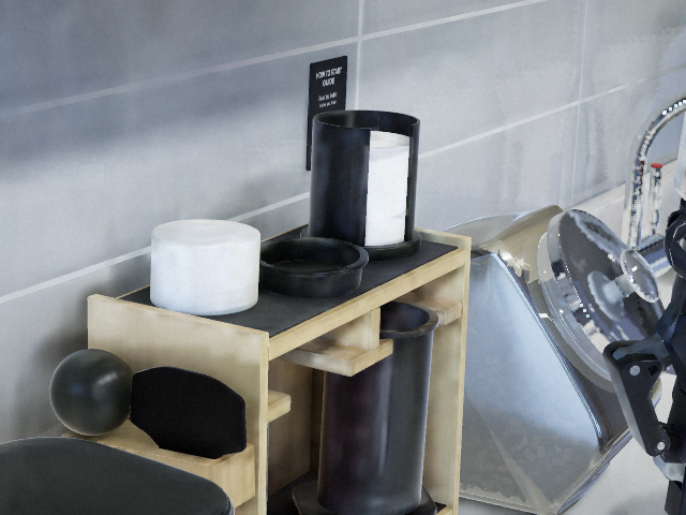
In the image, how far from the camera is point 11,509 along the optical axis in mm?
690

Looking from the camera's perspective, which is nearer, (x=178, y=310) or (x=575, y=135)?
(x=178, y=310)

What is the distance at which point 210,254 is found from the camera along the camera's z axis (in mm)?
1001

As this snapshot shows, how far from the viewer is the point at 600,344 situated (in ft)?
3.879

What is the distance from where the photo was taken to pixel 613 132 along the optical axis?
1.727m

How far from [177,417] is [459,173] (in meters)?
0.542

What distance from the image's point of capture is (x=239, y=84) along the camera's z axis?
1.161 metres

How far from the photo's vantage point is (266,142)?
1200 millimetres

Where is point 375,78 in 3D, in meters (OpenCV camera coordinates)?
(0.024, -0.129, 1.312)

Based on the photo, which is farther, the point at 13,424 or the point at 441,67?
the point at 441,67

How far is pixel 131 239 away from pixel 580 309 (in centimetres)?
29.9

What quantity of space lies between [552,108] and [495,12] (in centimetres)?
16.0

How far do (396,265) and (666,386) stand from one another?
0.463 m

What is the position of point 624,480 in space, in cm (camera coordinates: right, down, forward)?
(20.4, 16.1, 131.0)

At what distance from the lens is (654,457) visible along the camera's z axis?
967mm

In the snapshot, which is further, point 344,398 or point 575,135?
point 575,135

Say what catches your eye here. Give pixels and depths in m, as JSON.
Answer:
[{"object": "black holder", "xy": [376, 220], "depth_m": 1.128}, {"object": "black round shallow container", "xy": [321, 265], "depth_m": 1.100}, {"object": "white round container", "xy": [193, 270], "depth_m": 1.004}]

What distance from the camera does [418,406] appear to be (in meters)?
1.128
